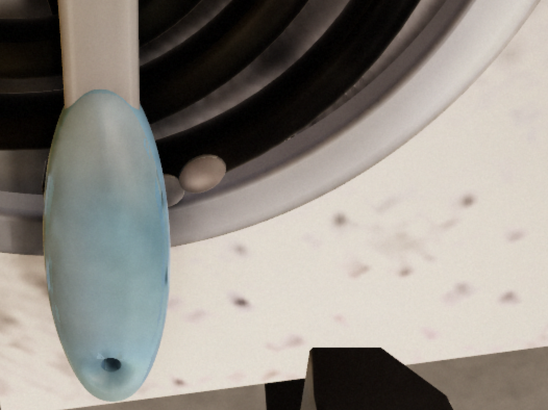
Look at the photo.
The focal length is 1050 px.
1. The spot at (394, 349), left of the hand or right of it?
Right
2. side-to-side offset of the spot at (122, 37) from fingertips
0.4 cm to the left
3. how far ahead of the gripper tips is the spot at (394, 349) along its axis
Approx. 5.6 cm
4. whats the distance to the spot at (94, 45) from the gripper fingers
Approx. 4.2 cm
